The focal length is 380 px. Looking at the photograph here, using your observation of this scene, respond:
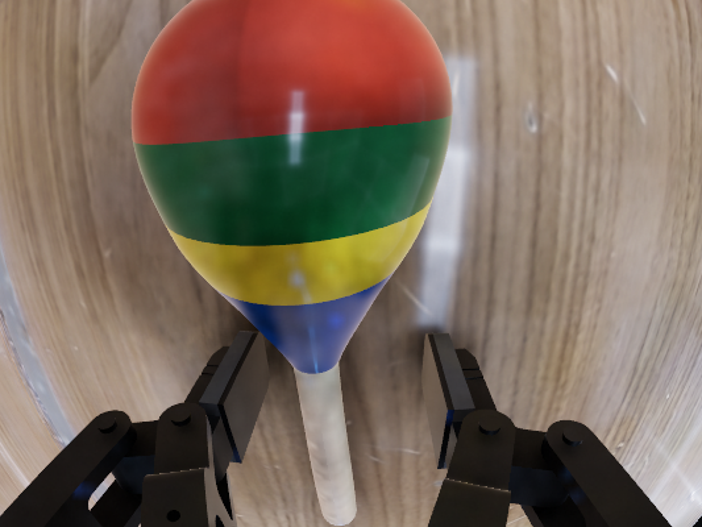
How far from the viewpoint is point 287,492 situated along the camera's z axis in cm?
15.4

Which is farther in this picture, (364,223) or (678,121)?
(678,121)

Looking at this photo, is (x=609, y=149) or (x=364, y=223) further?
(x=609, y=149)

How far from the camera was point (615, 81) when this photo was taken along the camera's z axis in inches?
3.51

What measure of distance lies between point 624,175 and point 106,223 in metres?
0.172

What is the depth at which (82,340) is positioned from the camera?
5.11 inches

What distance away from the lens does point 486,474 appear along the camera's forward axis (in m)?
0.061

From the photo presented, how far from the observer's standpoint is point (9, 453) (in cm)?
17.3

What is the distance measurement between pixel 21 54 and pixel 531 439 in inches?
7.97

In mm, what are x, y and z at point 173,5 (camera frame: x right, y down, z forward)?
(-54, -76, 88)

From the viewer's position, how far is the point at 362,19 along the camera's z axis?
4.4 centimetres

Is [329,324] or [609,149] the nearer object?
[329,324]

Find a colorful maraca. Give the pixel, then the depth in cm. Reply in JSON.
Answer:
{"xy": [252, 173], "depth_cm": 4.6}

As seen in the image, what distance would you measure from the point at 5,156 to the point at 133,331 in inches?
3.53

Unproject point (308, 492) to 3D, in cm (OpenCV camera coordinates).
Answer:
(-2.0, 10.4, 15.3)

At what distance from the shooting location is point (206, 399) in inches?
3.34

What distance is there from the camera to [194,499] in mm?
52

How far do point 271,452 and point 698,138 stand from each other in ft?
0.678
